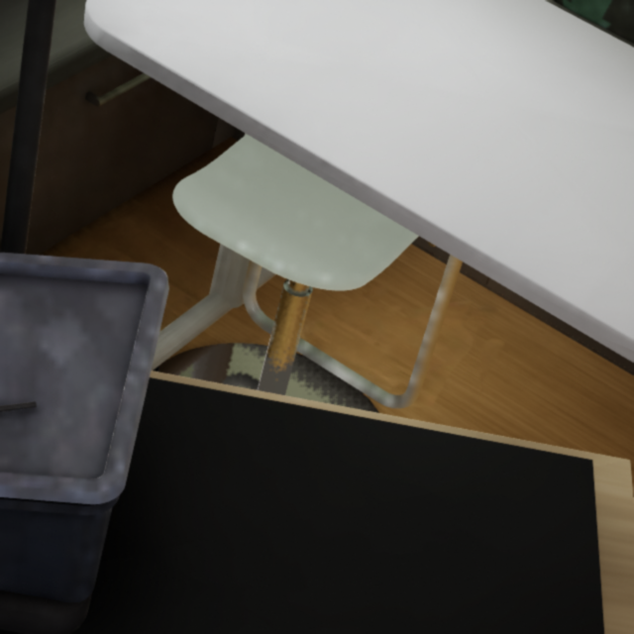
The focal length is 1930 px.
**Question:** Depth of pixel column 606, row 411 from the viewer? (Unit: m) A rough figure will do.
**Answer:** 3.8

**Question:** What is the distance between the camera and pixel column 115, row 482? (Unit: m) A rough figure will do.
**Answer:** 1.9

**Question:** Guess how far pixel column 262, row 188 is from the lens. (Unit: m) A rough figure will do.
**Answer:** 3.2

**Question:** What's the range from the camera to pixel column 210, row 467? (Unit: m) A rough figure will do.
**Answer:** 2.3

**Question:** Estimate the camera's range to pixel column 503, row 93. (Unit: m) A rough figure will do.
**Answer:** 3.2

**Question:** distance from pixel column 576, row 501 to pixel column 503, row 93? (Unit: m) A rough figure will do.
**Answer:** 1.0

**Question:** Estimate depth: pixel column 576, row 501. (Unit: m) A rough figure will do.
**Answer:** 2.4

